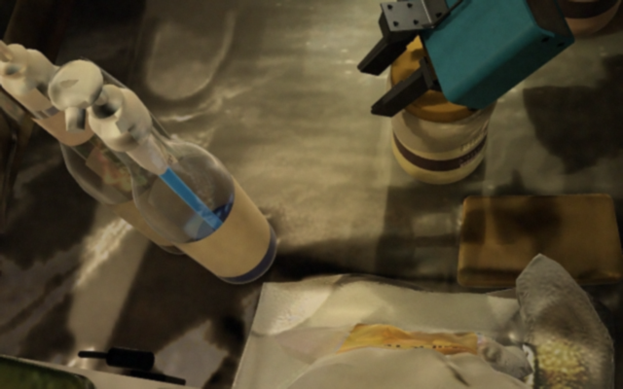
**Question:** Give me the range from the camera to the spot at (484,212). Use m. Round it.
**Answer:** 0.62

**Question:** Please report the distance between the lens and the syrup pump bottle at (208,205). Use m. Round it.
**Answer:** 0.49

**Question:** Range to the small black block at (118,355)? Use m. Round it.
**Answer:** 0.50

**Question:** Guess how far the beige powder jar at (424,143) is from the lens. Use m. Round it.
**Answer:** 0.59

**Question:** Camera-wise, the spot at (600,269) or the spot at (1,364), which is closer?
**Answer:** spot at (1,364)

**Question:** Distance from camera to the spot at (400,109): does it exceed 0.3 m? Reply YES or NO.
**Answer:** YES.

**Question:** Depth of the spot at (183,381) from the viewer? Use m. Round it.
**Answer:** 0.50

